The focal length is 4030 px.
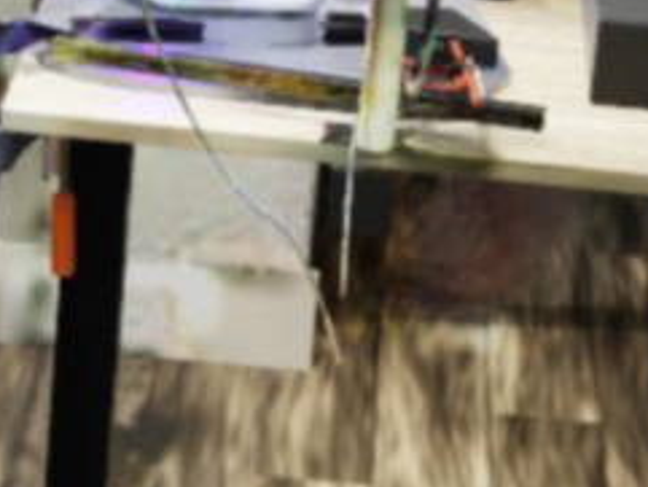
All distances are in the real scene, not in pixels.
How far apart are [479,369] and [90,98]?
1.915m

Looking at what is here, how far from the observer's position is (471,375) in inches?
221.11

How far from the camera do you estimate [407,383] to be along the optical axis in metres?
5.560

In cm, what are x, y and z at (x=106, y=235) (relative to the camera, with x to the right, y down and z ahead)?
(-22.3, -0.8, 414.2)

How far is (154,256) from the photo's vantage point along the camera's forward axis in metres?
5.527

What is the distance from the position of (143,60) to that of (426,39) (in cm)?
28.3

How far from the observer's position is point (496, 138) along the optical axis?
3795 millimetres

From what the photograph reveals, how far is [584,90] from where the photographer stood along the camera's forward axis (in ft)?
13.082

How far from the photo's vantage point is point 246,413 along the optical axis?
5.390 meters

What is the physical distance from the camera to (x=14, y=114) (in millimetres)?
3744

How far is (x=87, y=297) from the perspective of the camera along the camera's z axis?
4.163 m

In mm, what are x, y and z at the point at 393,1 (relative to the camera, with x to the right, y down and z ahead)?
(64, -220, 3673)

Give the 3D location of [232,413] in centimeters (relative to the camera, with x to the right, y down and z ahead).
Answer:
(-12.2, 22.6, 538.6)

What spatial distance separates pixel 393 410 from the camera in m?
5.451
